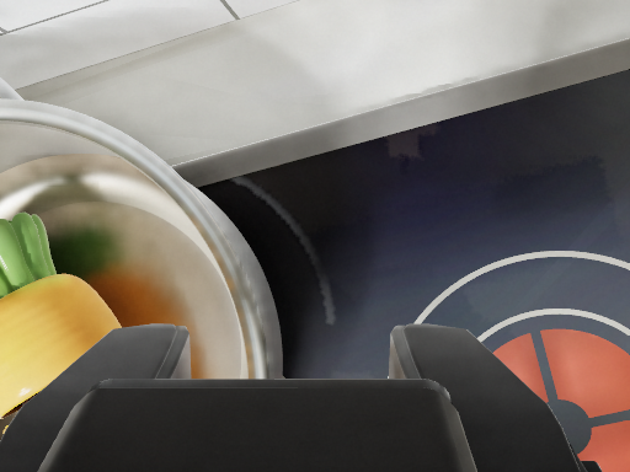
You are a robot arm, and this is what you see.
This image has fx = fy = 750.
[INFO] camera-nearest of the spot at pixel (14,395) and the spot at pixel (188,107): spot at pixel (14,395)
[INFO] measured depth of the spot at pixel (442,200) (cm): 19.5
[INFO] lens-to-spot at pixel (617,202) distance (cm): 18.8
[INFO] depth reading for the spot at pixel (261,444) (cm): 4.7
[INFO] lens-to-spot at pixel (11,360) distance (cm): 17.0
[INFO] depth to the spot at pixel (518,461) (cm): 8.1
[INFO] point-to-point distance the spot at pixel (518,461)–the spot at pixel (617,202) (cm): 12.4
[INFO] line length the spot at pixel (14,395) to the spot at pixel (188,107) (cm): 8.9
